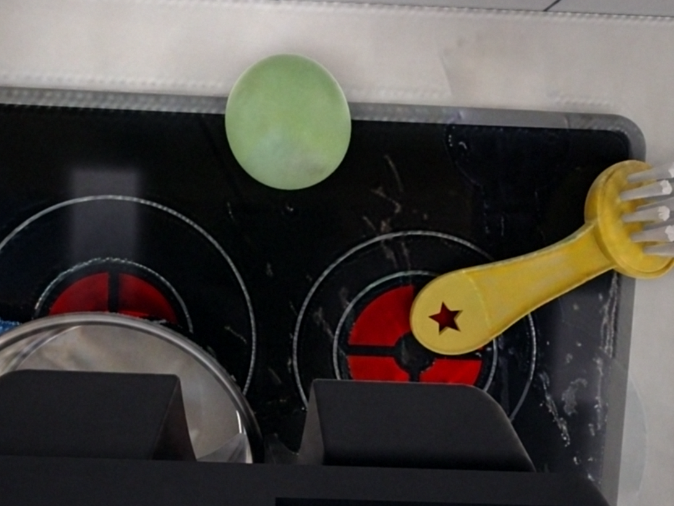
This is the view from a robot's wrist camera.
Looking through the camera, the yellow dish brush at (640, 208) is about 0.160 m away.
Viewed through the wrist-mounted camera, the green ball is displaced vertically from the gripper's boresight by 0.093 m up.
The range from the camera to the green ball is 0.134 m.
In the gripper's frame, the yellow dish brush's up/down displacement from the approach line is 0.066 m up.
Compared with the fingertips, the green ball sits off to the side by 0.015 m to the right.
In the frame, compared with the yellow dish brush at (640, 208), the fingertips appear lower.
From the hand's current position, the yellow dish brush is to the right.
